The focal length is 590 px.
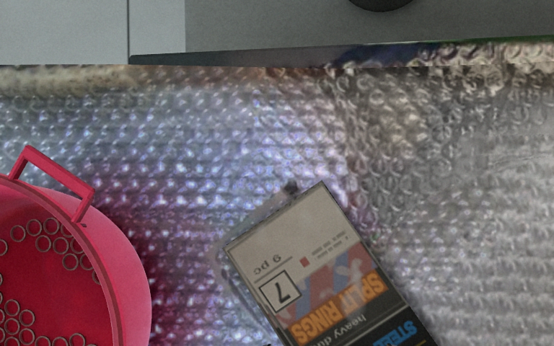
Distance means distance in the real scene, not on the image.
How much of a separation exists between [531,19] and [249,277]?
0.604 m

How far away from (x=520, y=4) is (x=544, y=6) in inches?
1.19

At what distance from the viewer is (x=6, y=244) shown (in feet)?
1.203

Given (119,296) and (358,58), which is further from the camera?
(358,58)

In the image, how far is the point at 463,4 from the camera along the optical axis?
77.7 cm

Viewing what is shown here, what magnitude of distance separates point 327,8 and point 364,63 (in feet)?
1.612

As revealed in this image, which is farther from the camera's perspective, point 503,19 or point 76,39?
point 76,39

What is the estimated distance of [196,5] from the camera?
33.05 inches

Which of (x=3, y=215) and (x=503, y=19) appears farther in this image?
(x=503, y=19)

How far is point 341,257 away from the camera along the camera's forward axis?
1.079ft

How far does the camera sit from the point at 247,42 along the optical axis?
827 mm

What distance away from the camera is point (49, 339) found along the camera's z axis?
36.3 cm

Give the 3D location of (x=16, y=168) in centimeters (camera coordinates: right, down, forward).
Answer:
(-12.3, -0.2, 27.8)

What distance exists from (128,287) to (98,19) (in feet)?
3.132

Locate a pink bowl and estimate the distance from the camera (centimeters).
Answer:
(106, 311), 35.7 centimeters

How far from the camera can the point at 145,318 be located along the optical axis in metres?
0.319

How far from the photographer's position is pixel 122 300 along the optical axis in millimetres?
288

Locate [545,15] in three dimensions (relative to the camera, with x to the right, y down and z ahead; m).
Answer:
(0.346, -0.203, 0.759)
